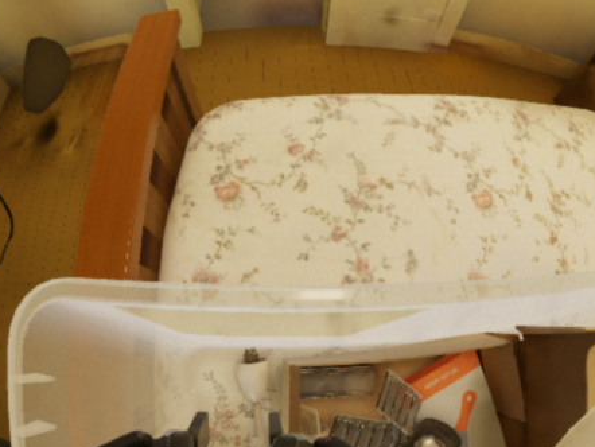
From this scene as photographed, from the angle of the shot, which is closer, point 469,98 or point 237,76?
point 469,98

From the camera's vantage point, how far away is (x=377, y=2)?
132.2 centimetres

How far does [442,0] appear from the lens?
127.9 centimetres

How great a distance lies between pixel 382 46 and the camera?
158.2 cm

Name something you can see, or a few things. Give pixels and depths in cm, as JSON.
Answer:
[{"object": "grey blade case", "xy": [356, 376], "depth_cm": 35.1}]

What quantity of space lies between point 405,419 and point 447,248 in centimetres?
22.3

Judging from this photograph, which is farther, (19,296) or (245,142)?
(19,296)

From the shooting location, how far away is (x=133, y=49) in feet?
1.289

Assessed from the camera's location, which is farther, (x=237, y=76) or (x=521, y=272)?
(x=237, y=76)

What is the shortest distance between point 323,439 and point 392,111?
47.1cm

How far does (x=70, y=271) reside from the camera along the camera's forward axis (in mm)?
1139

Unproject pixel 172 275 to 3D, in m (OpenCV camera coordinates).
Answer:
(-0.156, 0.065, 0.401)

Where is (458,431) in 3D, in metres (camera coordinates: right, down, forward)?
(0.199, 0.242, 0.318)

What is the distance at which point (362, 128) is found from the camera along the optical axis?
47.8cm

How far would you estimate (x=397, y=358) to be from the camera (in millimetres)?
289

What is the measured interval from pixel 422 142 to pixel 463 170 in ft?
0.249

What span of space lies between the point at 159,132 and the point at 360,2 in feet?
4.439

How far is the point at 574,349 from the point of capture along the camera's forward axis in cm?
27.1
